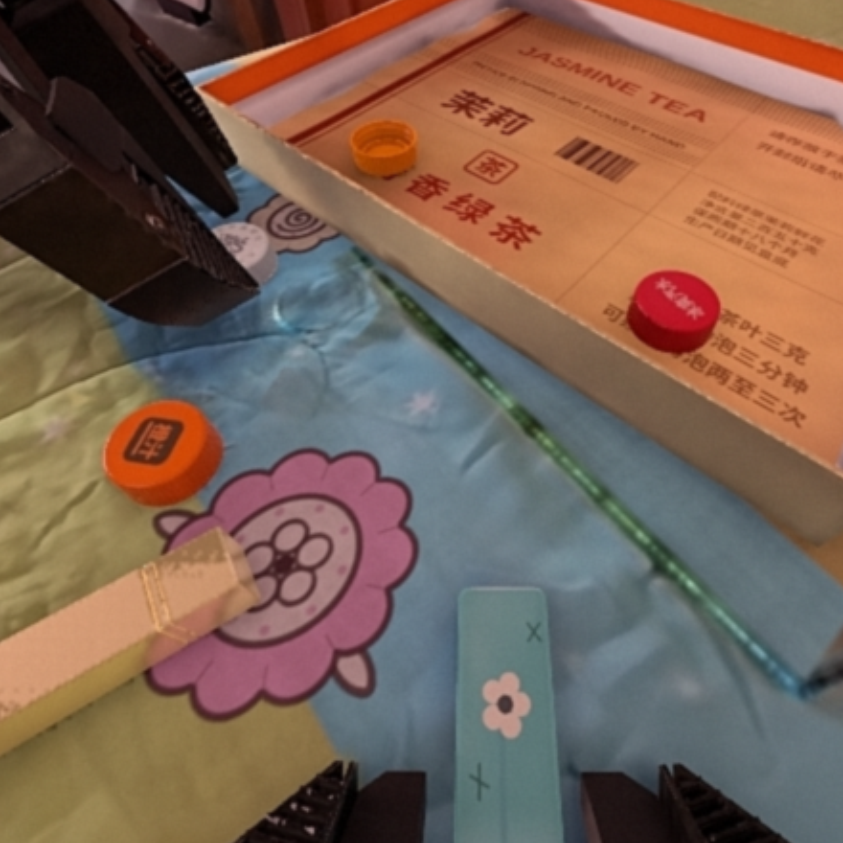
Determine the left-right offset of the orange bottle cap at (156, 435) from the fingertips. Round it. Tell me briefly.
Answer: Roughly 10 cm left.
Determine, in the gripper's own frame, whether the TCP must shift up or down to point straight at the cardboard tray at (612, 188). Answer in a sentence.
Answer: Move up.
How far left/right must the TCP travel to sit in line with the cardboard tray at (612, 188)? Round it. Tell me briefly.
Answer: Should be 6 cm right.
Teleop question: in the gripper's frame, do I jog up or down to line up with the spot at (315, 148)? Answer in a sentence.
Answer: In the end effector's frame, pointing straight at the spot at (315, 148) requires the gripper to move up.
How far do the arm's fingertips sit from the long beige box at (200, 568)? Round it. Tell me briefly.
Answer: Around 9 cm, I'd say.
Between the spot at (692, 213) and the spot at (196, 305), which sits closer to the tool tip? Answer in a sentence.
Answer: The spot at (196, 305) is the nearer one.
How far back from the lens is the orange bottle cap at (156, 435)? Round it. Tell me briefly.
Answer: About 17 cm.
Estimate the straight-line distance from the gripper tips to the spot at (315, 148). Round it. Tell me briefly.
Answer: Approximately 26 cm.
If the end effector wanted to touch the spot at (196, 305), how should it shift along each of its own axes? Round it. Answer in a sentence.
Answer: It's 9 cm left, 11 cm up and 5 cm forward in the gripper's frame.
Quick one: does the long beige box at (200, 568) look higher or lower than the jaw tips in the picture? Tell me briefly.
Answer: In the picture, the long beige box at (200, 568) appears higher than the jaw tips.
